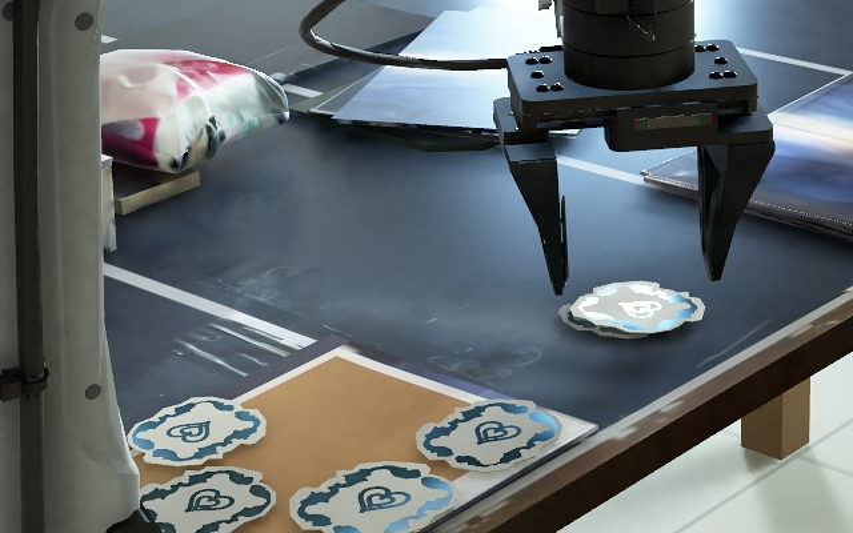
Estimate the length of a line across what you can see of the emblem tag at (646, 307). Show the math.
True size ≈ 6.1 cm
Opposite edges: (570, 307), (705, 307)
Apparent size = 705 − 570 = 135 px
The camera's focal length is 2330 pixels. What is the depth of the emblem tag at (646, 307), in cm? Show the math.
Distance = focal length × true size ÷ apparent size = 2330 × 6.1 ÷ 135 = 105.3 cm
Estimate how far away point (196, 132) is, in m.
1.216
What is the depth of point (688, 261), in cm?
111.9
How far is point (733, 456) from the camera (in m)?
2.326
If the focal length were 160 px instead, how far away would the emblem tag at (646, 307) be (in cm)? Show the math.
Distance = focal length × true size ÷ apparent size = 160 × 6.1 ÷ 135 = 7.2 cm
